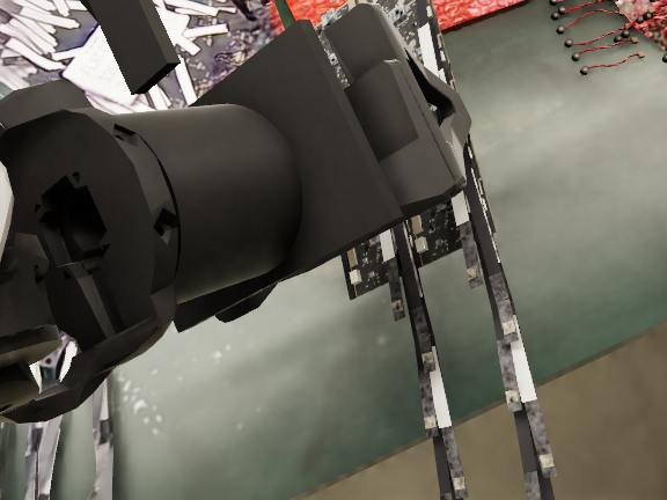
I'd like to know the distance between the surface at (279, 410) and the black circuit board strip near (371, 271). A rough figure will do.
0.13 m.
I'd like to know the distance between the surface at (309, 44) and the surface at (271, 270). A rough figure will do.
0.07 m.
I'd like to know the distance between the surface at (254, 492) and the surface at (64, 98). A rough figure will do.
0.27 m.
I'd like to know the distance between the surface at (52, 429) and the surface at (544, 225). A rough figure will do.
0.29 m.
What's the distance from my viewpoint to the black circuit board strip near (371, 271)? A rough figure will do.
0.35 m.
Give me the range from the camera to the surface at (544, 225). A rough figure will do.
0.47 m.
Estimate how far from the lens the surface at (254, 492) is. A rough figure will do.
0.43 m.
